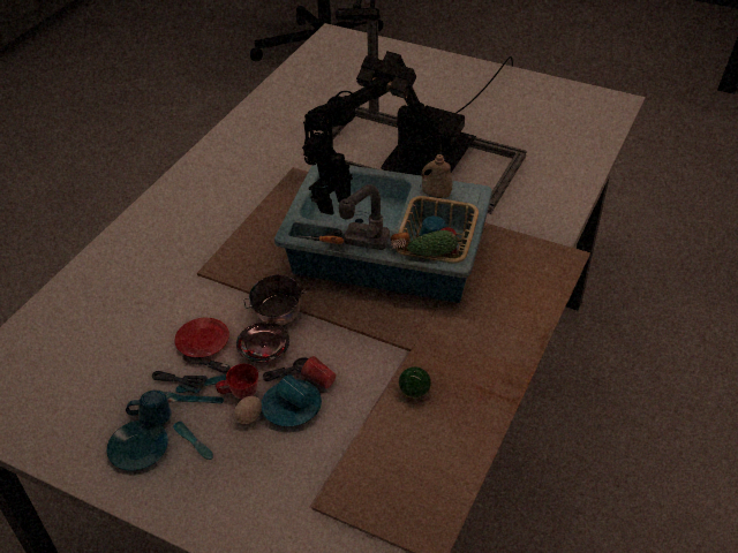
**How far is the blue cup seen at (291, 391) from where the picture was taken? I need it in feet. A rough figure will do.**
The camera is 5 ft from the blue cup seen at (291, 391).

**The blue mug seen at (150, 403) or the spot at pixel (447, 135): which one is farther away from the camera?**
The spot at pixel (447, 135) is more distant.

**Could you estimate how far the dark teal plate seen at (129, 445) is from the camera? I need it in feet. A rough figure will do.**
Depth: 5 ft.

